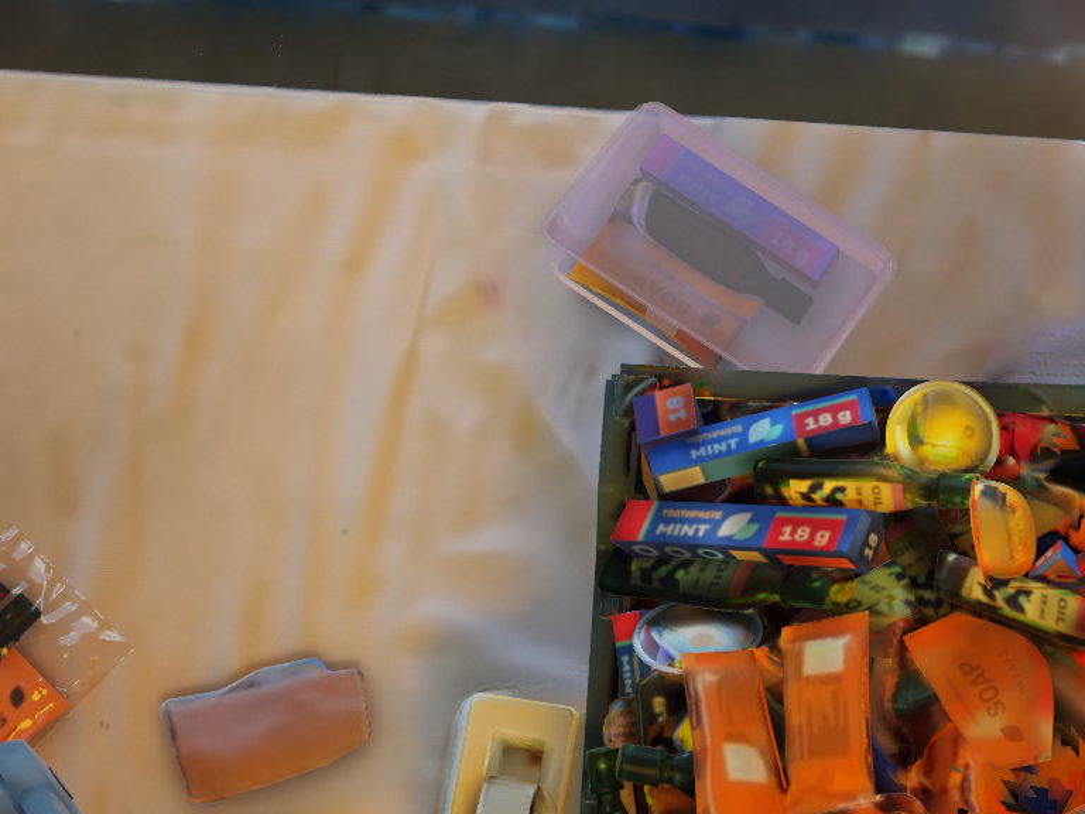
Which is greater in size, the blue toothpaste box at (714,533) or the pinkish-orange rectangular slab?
the blue toothpaste box
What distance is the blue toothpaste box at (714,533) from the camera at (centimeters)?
The depth is 190 cm.
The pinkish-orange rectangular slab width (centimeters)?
About 6 cm.
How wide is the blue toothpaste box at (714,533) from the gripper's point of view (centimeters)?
3 cm wide.
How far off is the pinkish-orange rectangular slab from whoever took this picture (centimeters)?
It's 213 cm away.
